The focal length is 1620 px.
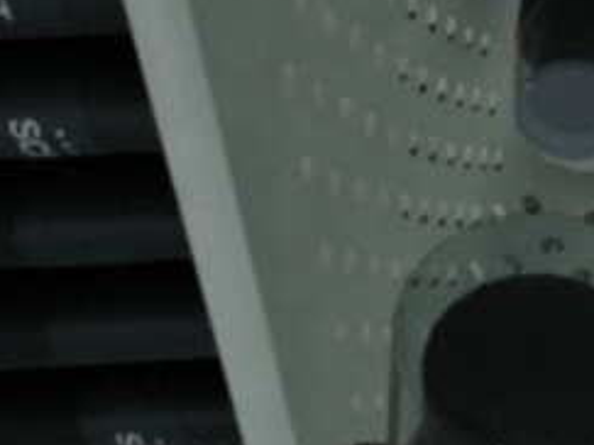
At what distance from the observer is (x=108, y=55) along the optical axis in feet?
0.833

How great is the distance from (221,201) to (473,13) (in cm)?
8.3

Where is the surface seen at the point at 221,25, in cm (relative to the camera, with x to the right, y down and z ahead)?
(-0.9, -2.3, 18.9)

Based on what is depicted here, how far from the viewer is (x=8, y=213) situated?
0.275 meters

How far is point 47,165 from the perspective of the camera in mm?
274

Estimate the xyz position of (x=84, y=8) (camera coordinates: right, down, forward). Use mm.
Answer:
(-31, -32, 243)

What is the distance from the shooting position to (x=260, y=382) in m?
0.218

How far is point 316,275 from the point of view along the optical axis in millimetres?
224

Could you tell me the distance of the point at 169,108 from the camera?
7.50 inches

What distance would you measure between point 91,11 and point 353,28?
4.4 centimetres

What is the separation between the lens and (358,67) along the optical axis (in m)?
0.226

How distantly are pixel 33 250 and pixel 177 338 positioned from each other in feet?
0.096

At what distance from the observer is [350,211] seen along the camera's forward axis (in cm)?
23.1

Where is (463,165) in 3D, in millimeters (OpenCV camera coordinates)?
(28, -10, 272)

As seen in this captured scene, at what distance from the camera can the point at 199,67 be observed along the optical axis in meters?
0.187
